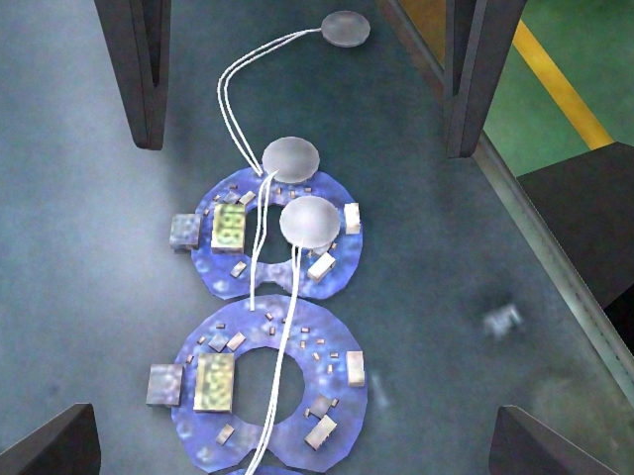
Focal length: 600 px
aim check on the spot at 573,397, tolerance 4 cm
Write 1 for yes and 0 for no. 0
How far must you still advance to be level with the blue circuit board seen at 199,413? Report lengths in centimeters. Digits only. 3.0
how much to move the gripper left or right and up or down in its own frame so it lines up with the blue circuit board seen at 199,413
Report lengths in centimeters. 2.3 left and 2.3 down
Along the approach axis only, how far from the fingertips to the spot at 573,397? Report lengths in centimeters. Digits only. 3.5
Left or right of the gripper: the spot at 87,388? left
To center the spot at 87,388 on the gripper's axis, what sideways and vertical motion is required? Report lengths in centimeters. 5.2 left and 2.1 down
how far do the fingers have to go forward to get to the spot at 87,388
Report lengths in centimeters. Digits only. 3.7
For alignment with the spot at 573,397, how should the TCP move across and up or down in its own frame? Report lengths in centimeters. 6.9 right and 2.3 down
